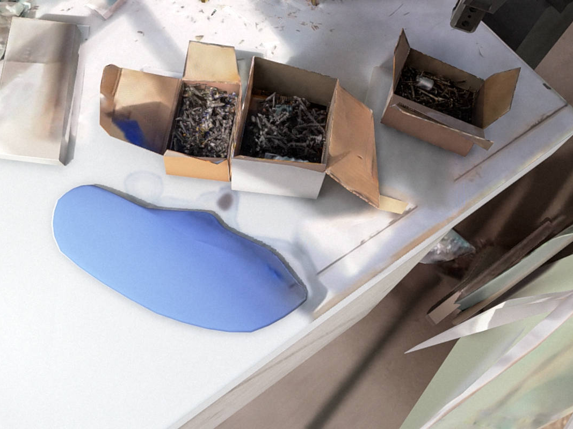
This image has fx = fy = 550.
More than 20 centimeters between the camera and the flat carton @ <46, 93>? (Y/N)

Y

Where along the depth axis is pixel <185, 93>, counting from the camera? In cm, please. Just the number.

53.2

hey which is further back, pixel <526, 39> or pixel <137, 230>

pixel <526, 39>

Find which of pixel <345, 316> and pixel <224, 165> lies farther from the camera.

pixel <345, 316>

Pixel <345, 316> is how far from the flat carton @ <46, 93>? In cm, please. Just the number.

63.3

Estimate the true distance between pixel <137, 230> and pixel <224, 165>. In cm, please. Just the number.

9.5

